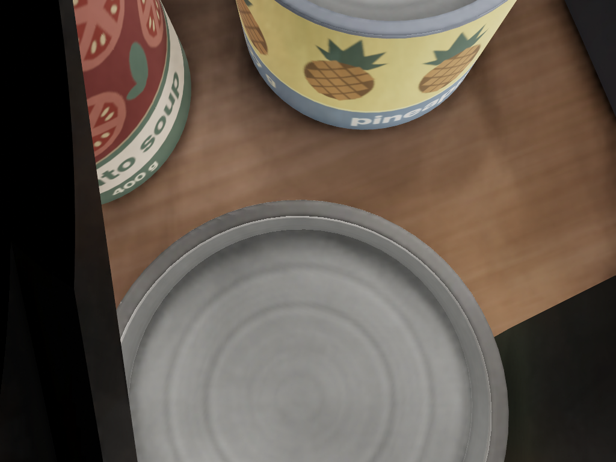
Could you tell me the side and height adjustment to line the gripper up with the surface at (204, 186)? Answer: 21mm to the left and 22mm up, then it's aligned.
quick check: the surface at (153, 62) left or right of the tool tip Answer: Easy: left.
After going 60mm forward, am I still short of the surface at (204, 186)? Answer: No.
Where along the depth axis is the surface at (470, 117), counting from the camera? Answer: It's roughly 153mm from the lens.
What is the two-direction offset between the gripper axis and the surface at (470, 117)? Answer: To line the gripper up with the surface at (470, 117) in its own frame, it should move 46mm to the right and 37mm up.
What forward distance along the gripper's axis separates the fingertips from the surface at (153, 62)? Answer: Approximately 27mm.
